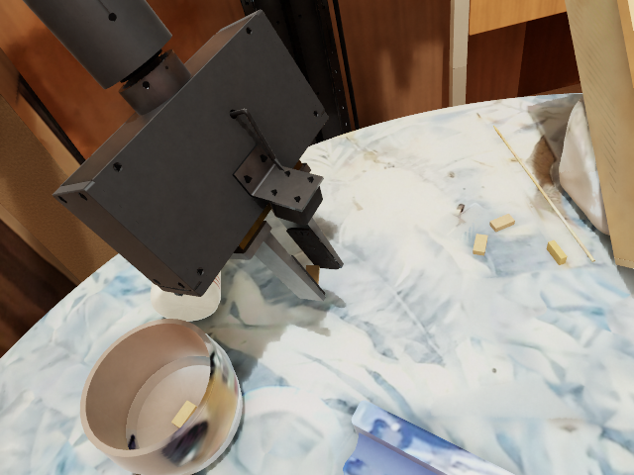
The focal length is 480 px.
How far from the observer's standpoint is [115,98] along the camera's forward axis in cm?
111.7

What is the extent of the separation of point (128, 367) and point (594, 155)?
1.345 ft

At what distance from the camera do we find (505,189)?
0.474 m

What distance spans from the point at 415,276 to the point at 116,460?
0.273 metres

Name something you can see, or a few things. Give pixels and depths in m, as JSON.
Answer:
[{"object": "pinkish-brown pot", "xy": [124, 409], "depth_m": 0.379}]

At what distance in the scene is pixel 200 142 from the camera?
260mm

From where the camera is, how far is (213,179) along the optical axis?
26.6 centimetres

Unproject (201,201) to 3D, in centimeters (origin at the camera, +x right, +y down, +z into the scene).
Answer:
(-6.3, -2.0, 26.1)

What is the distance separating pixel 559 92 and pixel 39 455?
1.084 meters

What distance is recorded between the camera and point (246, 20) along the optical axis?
0.953 feet

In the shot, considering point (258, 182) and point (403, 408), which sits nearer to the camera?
point (258, 182)

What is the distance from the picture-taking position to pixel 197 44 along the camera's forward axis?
1066mm

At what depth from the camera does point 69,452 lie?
15.46 inches

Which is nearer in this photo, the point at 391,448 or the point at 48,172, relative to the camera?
the point at 391,448

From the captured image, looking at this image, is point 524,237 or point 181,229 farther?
point 524,237

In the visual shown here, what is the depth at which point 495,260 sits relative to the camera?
42.5 centimetres

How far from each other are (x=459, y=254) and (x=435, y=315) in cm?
6.7

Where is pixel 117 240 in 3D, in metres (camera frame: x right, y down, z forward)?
(-0.105, 0.002, 0.254)
